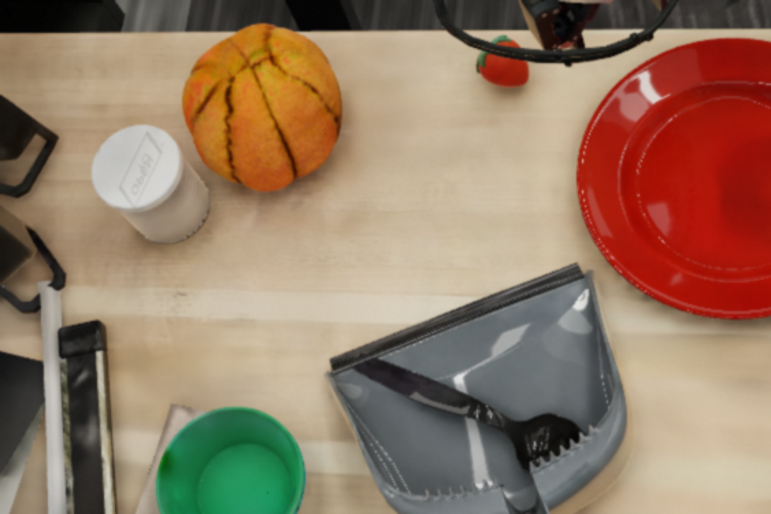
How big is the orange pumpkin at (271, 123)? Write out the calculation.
Physical size ≈ 13.5 cm
Edges: (225, 38), (301, 176)
Size in pixels = sqrt((301 - 225)^2 + (176 - 38)^2) = 158 px
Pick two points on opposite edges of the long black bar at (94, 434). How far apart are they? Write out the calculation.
Physical size ≈ 4.2 cm
Edges: (63, 436), (112, 433)
Size in pixels = sqrt((112 - 63)^2 + (436 - 433)^2) = 49 px
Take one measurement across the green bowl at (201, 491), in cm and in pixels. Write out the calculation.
Physical size ≈ 12.1 cm
Edges: (156, 476), (305, 476)
Size in pixels = 305 - 156 = 149 px
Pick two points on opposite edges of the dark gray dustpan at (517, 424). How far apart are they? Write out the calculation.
Physical size ≈ 20.5 cm
Edges: (374, 480), (624, 383)
Size in pixels = sqrt((624 - 374)^2 + (480 - 383)^2) = 268 px
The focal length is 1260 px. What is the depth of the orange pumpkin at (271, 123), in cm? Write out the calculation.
Distance from the camera = focal length * physical size / size in pixels = 1260 * 13.5 / 158 = 107.7 cm
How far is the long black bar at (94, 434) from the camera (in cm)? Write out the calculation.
Distance from the camera = focal length * physical size / size in pixels = 1260 * 4.2 / 49 = 108.0 cm
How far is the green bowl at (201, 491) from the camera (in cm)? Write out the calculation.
Distance from the camera = focal length * physical size / size in pixels = 1260 * 12.1 / 149 = 102.3 cm
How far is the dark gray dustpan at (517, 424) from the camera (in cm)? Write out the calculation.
Distance from the camera = focal length * physical size / size in pixels = 1260 * 20.5 / 268 = 96.4 cm
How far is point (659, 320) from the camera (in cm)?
104.5
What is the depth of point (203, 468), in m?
1.044
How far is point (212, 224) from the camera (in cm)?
114.2
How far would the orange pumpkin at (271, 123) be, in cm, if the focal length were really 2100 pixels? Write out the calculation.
Distance from the camera = focal length * physical size / size in pixels = 2100 * 13.5 / 158 = 179.4 cm
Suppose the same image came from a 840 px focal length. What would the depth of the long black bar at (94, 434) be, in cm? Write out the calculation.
Distance from the camera = focal length * physical size / size in pixels = 840 * 4.2 / 49 = 72.0 cm
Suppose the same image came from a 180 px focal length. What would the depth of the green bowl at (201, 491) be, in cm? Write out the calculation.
Distance from the camera = focal length * physical size / size in pixels = 180 * 12.1 / 149 = 14.6 cm
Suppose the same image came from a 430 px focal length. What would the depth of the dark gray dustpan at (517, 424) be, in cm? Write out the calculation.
Distance from the camera = focal length * physical size / size in pixels = 430 * 20.5 / 268 = 32.9 cm
